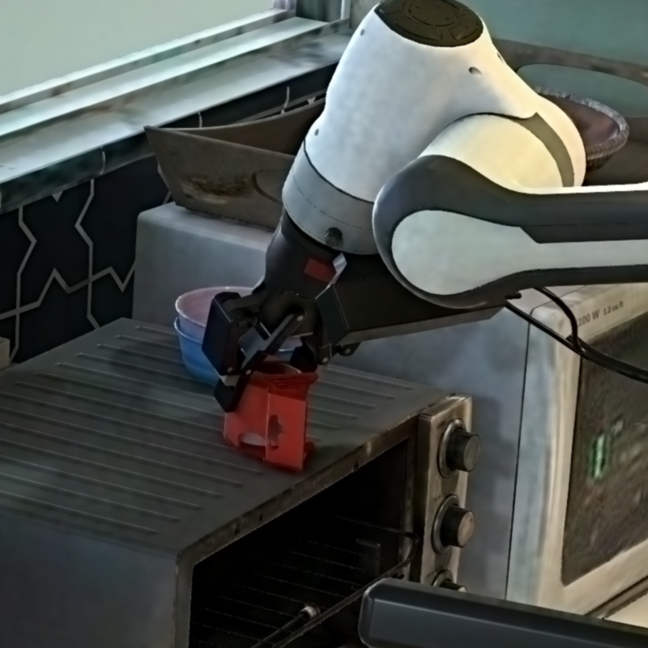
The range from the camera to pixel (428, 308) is 2.37 meters.
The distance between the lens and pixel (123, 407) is 2.57 meters.
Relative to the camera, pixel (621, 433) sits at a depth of 2.81 meters.
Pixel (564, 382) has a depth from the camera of 2.72 meters.
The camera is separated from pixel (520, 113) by 2.30 meters.
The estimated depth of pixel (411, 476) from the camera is 2.61 meters.
